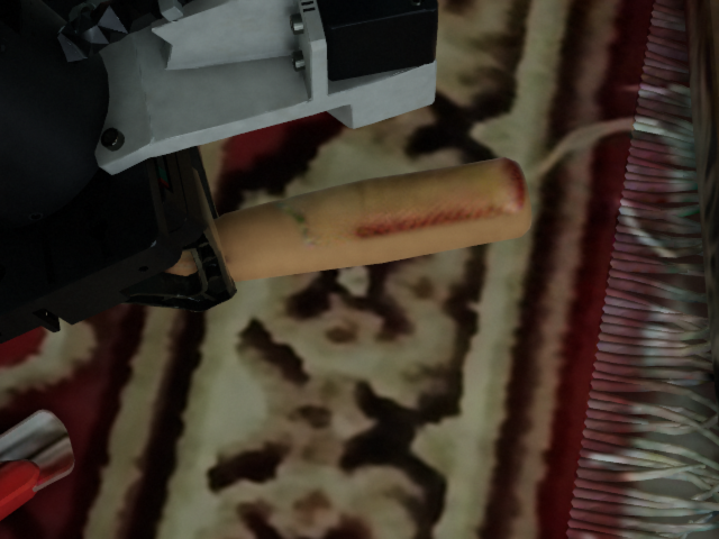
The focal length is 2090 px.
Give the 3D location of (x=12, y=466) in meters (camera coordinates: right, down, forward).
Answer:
(-0.108, 0.062, 0.654)

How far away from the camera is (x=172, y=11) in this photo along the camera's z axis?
0.52 meters

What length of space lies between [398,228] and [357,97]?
0.291 feet

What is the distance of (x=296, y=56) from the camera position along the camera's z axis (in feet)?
1.75

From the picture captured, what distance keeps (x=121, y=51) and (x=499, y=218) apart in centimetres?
14.2

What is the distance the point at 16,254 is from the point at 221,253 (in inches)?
2.89

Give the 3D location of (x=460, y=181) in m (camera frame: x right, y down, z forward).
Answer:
(0.030, -0.026, 0.629)

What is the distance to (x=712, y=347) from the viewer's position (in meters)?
0.70

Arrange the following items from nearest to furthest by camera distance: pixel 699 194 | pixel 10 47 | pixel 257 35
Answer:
1. pixel 10 47
2. pixel 257 35
3. pixel 699 194

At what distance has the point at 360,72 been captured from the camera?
537 millimetres

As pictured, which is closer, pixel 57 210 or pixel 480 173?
pixel 57 210

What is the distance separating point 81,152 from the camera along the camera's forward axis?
52.9cm

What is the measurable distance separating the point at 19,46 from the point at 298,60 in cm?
7.3

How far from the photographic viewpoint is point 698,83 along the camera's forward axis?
0.74m

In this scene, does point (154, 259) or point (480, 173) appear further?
point (480, 173)

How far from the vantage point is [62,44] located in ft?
1.71

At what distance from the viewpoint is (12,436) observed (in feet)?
2.17
